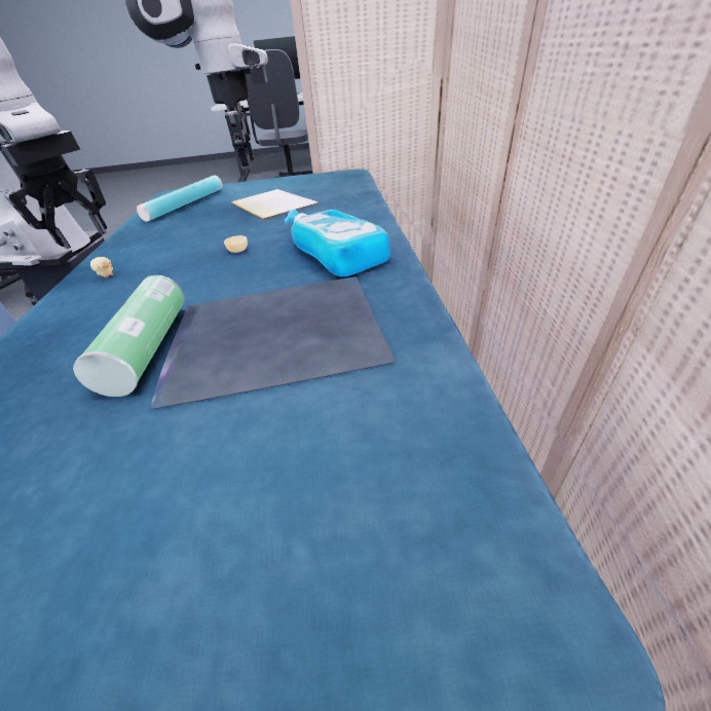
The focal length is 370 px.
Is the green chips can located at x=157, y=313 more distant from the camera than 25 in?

No.

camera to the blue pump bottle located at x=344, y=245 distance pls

Roughly 24.4 in.

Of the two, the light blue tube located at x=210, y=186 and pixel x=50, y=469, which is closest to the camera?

I'd say pixel x=50, y=469.

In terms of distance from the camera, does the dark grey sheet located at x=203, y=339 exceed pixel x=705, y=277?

Yes.

